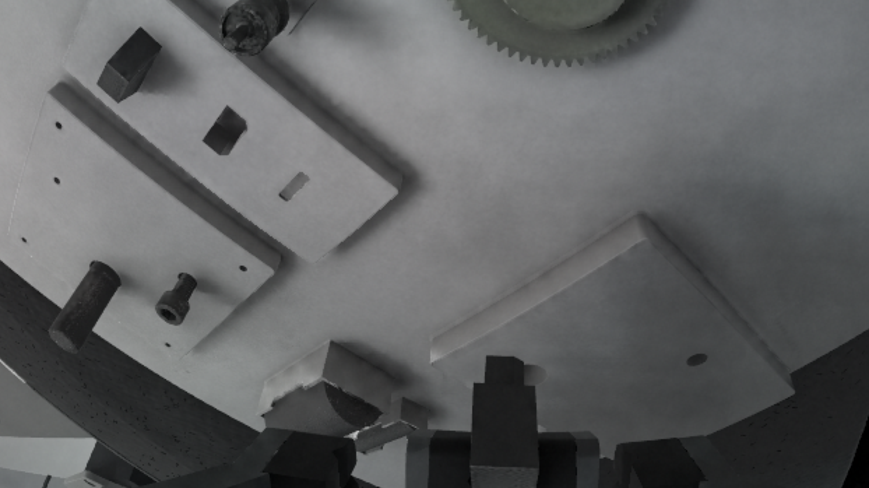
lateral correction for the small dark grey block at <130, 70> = left
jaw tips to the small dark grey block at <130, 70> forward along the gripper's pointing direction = 48 mm
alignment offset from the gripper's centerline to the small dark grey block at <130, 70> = left 101 mm, then up 80 mm
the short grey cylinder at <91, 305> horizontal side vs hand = left
